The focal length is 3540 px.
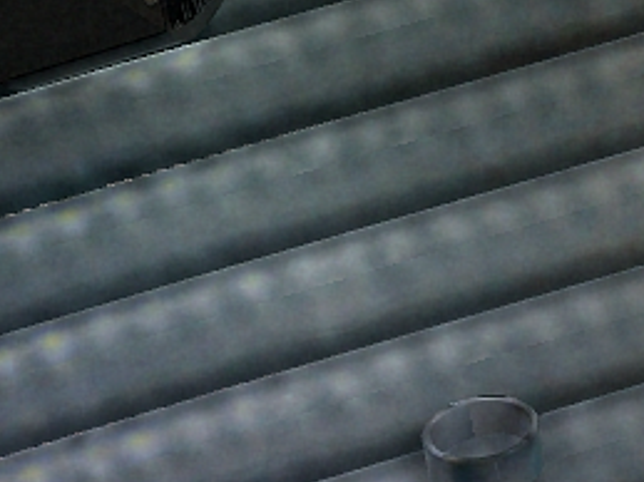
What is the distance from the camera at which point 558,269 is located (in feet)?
1.802

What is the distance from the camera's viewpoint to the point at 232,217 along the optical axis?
1.792 ft

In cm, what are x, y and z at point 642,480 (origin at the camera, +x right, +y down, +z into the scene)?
(4.9, 3.7, 54.0)

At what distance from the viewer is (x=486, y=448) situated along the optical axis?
1.768 ft

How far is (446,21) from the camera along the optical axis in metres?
0.556

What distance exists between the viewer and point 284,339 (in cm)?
54.2

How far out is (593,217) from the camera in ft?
1.799

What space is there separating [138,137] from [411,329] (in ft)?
0.170

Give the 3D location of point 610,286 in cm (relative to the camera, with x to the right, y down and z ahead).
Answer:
(4.5, 0.7, 54.8)

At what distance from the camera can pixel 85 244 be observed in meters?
0.543

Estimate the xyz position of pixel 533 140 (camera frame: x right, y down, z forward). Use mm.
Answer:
(33, -16, 553)

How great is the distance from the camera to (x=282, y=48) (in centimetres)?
55.4

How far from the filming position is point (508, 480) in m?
0.527
